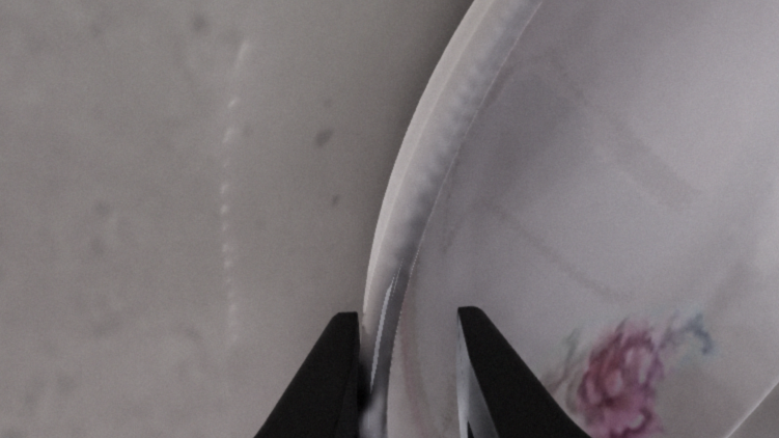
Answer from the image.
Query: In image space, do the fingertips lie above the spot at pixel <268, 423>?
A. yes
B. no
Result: A
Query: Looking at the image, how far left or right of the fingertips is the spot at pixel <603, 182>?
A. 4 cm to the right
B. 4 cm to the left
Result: A
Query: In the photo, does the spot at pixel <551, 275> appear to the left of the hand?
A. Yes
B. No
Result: B
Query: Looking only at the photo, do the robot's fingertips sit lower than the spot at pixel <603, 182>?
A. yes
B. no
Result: A
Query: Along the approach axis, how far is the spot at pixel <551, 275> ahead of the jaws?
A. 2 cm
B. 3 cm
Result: B
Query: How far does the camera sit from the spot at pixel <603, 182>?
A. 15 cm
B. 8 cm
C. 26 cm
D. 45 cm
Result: A
